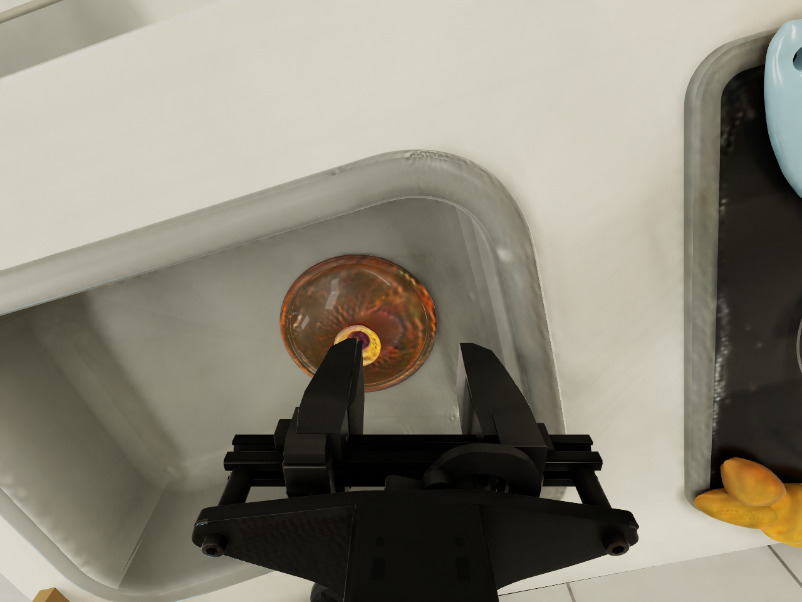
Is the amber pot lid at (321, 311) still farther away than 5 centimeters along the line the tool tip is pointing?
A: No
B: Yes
B
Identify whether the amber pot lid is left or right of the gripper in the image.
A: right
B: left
B
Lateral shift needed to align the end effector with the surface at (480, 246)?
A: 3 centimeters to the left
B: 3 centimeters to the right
B
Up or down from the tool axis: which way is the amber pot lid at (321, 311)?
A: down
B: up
A
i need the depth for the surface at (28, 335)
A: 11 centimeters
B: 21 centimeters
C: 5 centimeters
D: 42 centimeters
B
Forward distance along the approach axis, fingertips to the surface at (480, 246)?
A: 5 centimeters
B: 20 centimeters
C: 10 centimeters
A
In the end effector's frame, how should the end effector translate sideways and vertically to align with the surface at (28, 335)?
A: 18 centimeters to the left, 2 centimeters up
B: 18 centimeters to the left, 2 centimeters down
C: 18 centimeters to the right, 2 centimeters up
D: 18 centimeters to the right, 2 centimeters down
B
